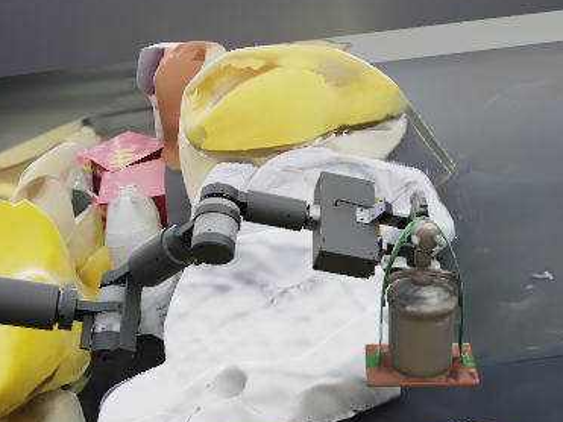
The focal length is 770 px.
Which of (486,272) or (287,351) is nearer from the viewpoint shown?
(287,351)

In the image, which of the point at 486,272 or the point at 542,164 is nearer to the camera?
the point at 486,272

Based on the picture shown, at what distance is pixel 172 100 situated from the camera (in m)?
2.50

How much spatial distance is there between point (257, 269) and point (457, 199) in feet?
2.27

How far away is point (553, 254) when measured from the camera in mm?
1721

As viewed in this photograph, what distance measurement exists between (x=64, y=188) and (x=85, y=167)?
364 mm

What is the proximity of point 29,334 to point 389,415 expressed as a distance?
71.6 centimetres

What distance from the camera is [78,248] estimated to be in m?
2.33

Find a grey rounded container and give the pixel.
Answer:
[419,290]

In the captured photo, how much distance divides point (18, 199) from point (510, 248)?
1307 millimetres

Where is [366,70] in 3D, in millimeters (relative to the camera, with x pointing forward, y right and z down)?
(1811, 197, -323)

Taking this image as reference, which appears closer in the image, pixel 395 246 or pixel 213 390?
pixel 395 246

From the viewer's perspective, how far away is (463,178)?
2120 mm

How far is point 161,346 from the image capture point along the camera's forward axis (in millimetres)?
2029

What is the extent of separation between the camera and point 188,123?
1.82 m

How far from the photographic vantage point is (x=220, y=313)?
5.019 feet

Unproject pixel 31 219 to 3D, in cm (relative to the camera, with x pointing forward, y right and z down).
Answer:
(189.6, -61.9, 2.2)

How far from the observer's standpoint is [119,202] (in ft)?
7.12
